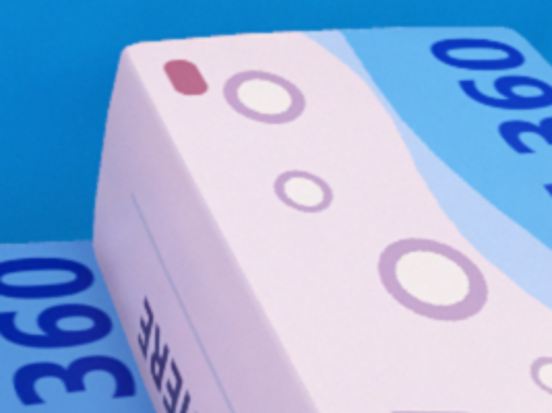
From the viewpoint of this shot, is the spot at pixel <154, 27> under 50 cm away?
yes
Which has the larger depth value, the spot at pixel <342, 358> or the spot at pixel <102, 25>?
spot at pixel <102, 25>
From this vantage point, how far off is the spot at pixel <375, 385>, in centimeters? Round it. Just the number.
20
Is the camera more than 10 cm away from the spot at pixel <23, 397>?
yes
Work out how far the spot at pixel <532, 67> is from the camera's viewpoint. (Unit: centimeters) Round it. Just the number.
27
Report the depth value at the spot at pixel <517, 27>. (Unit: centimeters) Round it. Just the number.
33
